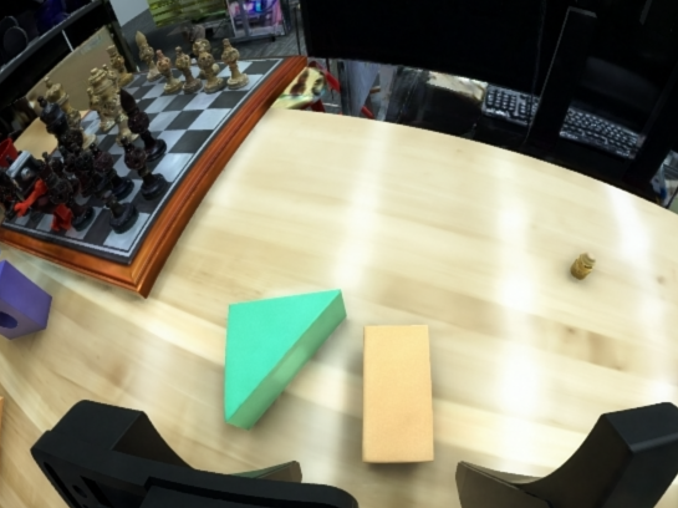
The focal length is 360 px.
What's the camera's distance to the black bishop at [138, 116]? I need it in inches. Format: JSON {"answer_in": 12.2}
Give me the range from the camera to the green triangle block at [270, 349]. I need it in inches. Format: JSON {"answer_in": 7.8}
What is the distance between the camera and the purple block at [15, 310]? I need it in inches. Format: JSON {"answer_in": 9.3}
What's the difference between how far the spot at pixel [107, 320] is and how far the spot at pixel [314, 473] is from the camera? I need it in inches. Format: JSON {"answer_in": 3.2}
please estimate depth for the spot at pixel [445, 275]
I need it in inches. Format: JSON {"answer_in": 9.9}
Which sits in front relative to the camera, the spot at pixel [80, 156] or the spot at pixel [88, 142]? Format: JSON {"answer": "spot at pixel [80, 156]"}
